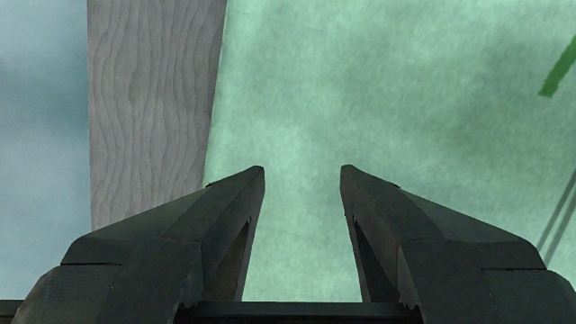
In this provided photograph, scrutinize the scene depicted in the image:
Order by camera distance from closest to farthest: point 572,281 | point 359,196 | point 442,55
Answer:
point 359,196, point 442,55, point 572,281

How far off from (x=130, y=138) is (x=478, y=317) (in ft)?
0.520

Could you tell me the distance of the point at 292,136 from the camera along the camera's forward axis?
0.592 feet

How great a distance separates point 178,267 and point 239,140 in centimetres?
10.5

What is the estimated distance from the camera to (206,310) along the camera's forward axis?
87 millimetres

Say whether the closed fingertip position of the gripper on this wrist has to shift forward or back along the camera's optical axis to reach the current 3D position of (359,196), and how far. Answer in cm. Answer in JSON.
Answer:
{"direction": "back", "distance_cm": 3.8}

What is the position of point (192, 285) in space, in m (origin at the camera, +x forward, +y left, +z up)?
(0.085, 0.018, -0.023)

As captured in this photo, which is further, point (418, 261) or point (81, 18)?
point (81, 18)

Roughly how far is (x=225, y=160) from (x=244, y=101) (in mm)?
27

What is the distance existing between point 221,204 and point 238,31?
7.9cm

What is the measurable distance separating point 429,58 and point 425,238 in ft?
0.306

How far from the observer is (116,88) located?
18.6cm

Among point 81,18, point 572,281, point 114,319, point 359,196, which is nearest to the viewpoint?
point 114,319

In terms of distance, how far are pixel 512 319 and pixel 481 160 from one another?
11.3 centimetres

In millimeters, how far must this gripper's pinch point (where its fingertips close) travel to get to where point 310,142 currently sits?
22

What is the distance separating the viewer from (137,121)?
0.191 metres

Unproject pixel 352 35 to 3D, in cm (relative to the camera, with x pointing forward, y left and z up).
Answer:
(16.3, -2.3, 4.5)

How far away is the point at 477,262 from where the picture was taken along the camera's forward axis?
0.082m

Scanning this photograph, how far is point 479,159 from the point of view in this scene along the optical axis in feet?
0.577

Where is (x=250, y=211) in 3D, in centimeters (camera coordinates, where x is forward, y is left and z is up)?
(14.1, 1.1, -1.5)

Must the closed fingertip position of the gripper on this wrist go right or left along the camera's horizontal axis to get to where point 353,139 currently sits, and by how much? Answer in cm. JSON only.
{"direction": "right", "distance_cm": 2.0}

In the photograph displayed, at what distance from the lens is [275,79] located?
0.566 ft

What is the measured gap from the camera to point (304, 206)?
0.630 ft

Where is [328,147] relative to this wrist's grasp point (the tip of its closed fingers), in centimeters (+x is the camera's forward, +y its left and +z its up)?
(1.6, -1.1, 1.2)

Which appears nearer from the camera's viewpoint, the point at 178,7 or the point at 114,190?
the point at 178,7

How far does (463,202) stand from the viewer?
183 mm
